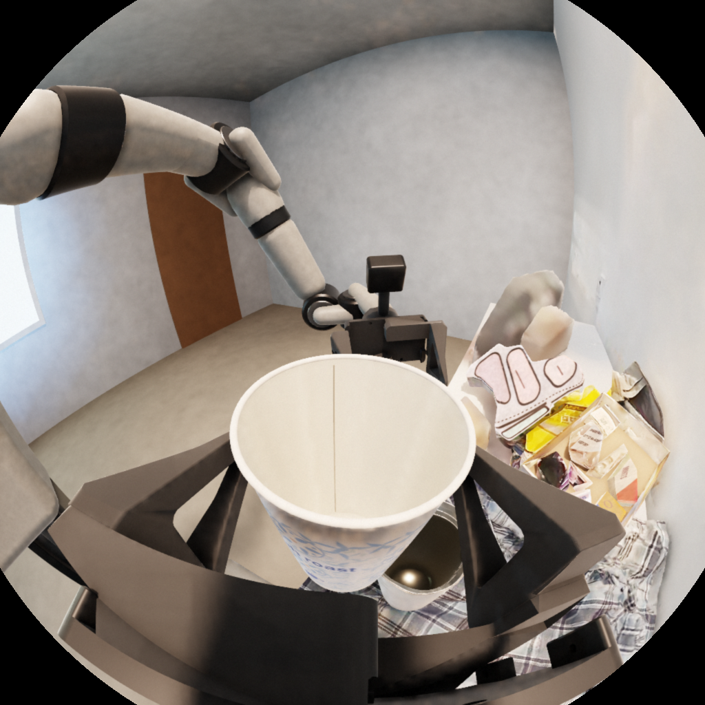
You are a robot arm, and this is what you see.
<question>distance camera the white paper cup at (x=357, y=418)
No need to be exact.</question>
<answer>15 cm</answer>
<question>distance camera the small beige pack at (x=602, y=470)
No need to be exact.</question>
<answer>29 cm</answer>
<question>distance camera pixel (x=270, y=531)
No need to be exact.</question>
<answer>102 cm</answer>
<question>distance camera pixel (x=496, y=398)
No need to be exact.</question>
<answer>47 cm</answer>
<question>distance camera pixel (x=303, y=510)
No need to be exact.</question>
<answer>6 cm</answer>
